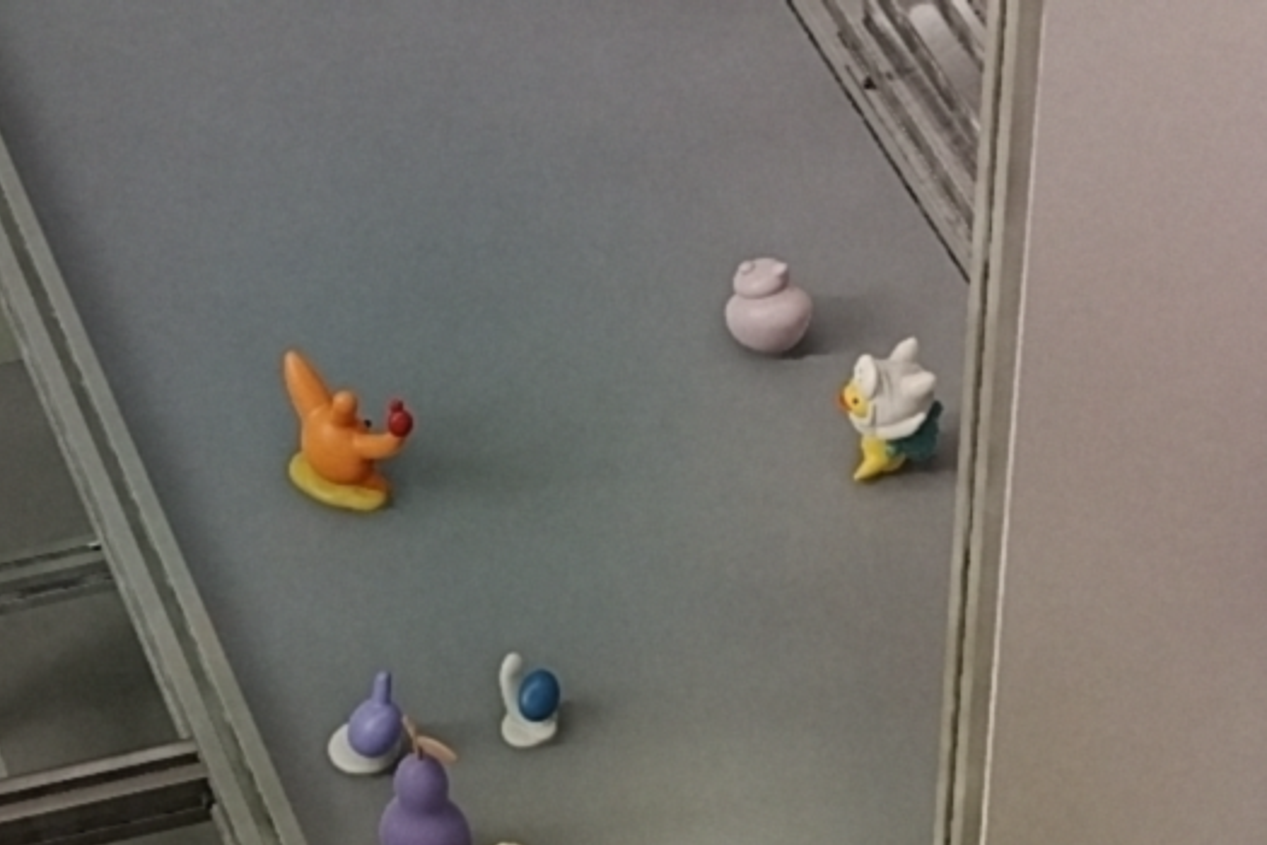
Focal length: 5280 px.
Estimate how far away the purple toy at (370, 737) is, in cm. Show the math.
Real span ≈ 4.1 cm
Opposite edges: (346, 772), (395, 704)
Span in pixels = √((395 - 346)² + (772 - 704)²) = 84 px
Depth = focal length · real span / span in pixels = 5280 · 4.1 / 84 = 257.7 cm
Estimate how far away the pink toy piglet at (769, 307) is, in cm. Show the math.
Real span ≈ 4.9 cm
Opposite edges: (758, 349), (781, 263)
Span in pixels = √((781 - 758)² + (349 - 263)²) = 89 px
Depth = focal length · real span / span in pixels = 5280 · 4.9 / 89 = 290.7 cm
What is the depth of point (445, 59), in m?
2.980
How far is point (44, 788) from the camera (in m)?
2.508
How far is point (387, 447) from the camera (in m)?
2.643
